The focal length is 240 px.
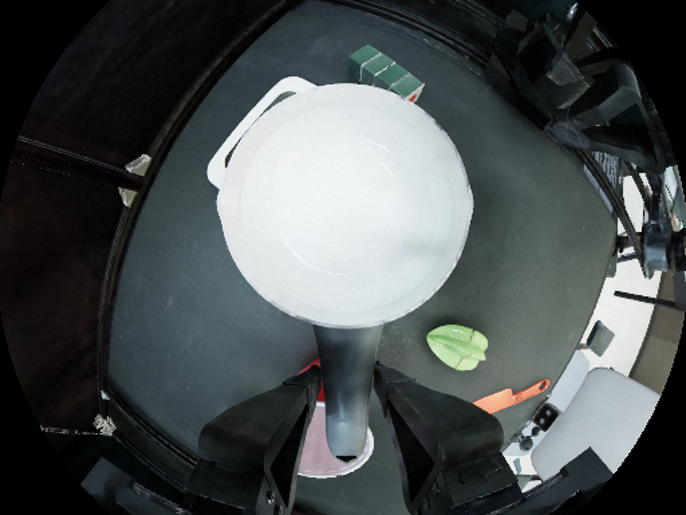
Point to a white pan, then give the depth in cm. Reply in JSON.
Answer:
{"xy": [379, 176], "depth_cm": 12.9}

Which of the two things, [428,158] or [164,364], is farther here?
[164,364]

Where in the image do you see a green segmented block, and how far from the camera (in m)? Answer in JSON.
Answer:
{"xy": [394, 74], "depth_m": 0.211}

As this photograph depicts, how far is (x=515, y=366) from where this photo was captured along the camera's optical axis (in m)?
0.262

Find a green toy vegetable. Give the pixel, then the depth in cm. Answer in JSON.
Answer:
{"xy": [448, 352], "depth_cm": 23.3}

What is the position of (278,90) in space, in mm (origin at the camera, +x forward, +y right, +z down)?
(216, -73, -187)

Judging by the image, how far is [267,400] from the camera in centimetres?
7.2

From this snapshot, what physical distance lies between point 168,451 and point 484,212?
2.184 ft

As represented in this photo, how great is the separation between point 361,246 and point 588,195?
0.449 m

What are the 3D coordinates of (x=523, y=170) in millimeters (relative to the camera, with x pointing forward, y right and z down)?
(250, 249, -119)

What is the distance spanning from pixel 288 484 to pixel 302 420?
0.032 metres

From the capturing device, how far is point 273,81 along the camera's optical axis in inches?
9.76

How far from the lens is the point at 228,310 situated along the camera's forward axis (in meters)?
0.262

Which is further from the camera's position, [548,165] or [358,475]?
[358,475]

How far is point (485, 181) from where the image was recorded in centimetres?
25.2

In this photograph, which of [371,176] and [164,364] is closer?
[371,176]

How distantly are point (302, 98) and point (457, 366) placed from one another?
0.284 meters

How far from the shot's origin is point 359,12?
0.789 ft

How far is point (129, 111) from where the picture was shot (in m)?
0.165

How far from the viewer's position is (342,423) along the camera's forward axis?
0.331 ft
